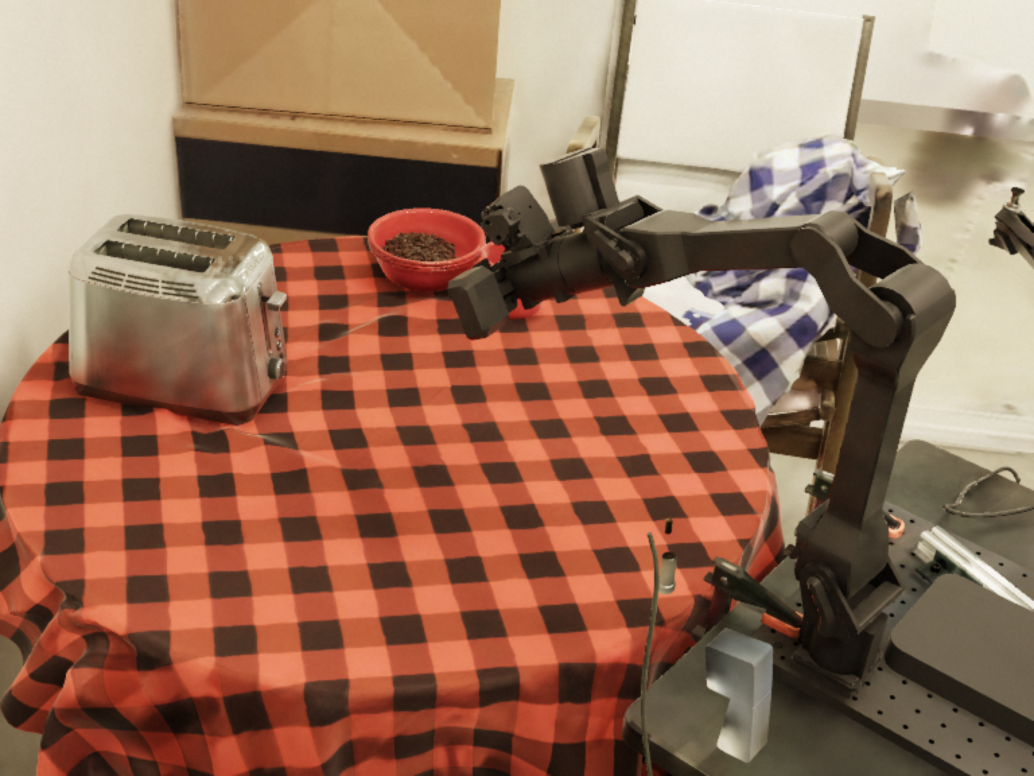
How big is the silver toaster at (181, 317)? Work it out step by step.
Actual size ≈ 25.0 cm
Endpoints: (68, 297), (283, 336)
Size in the image = √((283 − 68)² + (336 − 297)²) = 219 px
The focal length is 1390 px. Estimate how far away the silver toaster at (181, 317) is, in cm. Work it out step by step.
Depth = focal length × actual size / size in the image = 1390 × 25.0 / 219 = 158.7 cm
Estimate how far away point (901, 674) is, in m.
1.306
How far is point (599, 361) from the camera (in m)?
1.815
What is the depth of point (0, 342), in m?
1.786
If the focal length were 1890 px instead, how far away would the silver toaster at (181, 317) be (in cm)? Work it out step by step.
Depth = focal length × actual size / size in the image = 1890 × 25.0 / 219 = 215.8 cm
